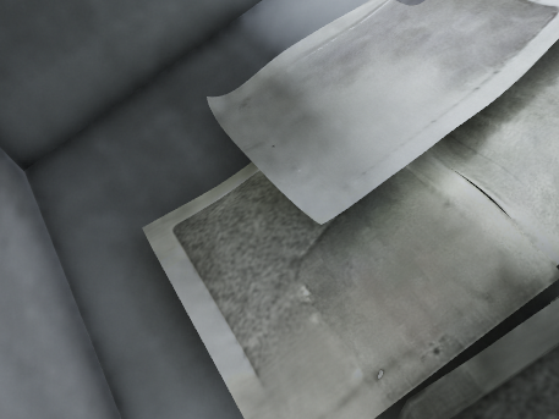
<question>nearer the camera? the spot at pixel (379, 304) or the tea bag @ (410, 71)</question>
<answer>The spot at pixel (379, 304).</answer>
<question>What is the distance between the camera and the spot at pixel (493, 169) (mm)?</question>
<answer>Around 148 millimetres.</answer>
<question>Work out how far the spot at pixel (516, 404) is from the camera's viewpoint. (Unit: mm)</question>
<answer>Around 117 millimetres.</answer>
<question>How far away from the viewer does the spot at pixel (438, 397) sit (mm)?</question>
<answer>Around 122 millimetres.</answer>
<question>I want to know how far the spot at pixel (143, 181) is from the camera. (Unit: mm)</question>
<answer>Around 209 millimetres.</answer>
